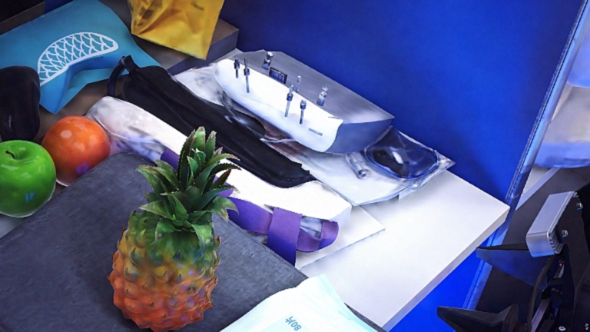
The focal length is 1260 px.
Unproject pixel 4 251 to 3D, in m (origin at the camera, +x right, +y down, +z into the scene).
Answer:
(-0.293, 0.086, 1.271)

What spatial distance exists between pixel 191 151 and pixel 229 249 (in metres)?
0.223

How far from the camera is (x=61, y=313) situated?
1237 mm

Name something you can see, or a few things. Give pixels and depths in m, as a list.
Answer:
- pineapple [173, 297]: 1.197 m

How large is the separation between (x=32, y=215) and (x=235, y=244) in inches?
8.48

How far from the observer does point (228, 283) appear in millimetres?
1319

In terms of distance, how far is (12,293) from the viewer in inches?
48.76

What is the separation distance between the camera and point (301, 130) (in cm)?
147.8

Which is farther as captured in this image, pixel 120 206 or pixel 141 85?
pixel 141 85

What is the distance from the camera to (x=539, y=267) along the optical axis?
1.166 metres

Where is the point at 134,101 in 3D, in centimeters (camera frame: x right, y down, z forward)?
(-19.1, -7.7, 149.4)

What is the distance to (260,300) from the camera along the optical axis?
1.309m

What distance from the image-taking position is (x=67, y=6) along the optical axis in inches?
64.21

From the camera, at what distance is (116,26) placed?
63.15 inches

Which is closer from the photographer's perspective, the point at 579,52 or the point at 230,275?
the point at 230,275

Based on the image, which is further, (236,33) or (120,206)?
(236,33)

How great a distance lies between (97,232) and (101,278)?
0.057 metres

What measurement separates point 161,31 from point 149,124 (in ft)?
0.697
